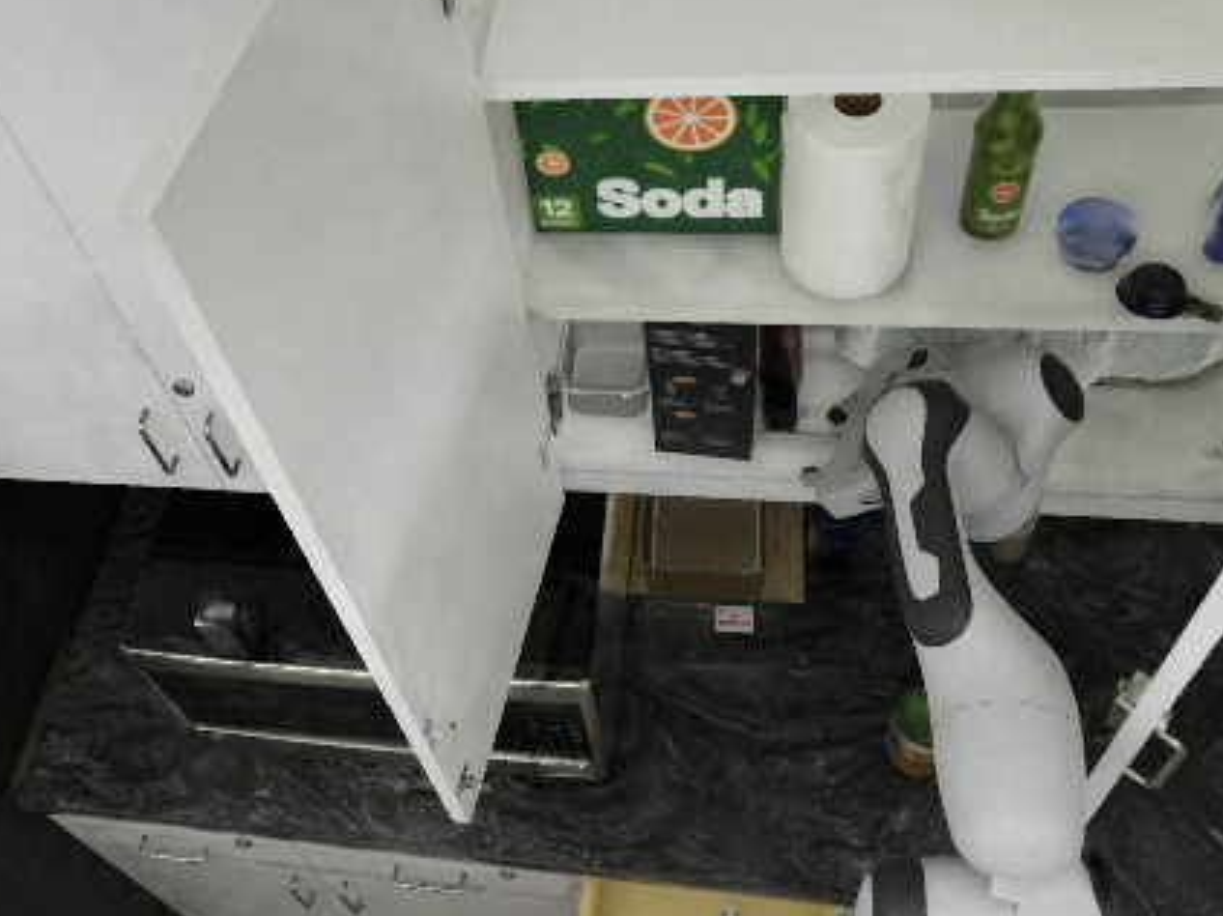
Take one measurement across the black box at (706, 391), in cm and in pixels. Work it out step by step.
Real span ≈ 11.1 cm
Endpoints: (649, 391), (756, 391)
Apparent span = 756 - 649 = 107 px
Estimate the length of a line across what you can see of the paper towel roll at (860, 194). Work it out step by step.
Real span ≈ 11.2 cm
Endpoints: (783, 192), (915, 196)
Apparent span = √((915 - 783)² + (196 - 192)²) = 132 px
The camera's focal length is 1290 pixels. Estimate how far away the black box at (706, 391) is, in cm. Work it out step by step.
Distance = focal length · real span / apparent span = 1290 · 11.1 / 107 = 133.8 cm
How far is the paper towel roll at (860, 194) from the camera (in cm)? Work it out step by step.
Distance = focal length · real span / apparent span = 1290 · 11.2 / 132 = 109.5 cm
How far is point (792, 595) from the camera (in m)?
1.90
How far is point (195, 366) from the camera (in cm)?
140.1
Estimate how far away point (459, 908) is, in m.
2.05
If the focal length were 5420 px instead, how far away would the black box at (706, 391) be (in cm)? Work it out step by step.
Distance = focal length · real span / apparent span = 5420 · 11.1 / 107 = 562.3 cm
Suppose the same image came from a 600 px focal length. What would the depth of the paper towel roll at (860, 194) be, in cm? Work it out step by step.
Distance = focal length · real span / apparent span = 600 · 11.2 / 132 = 50.9 cm
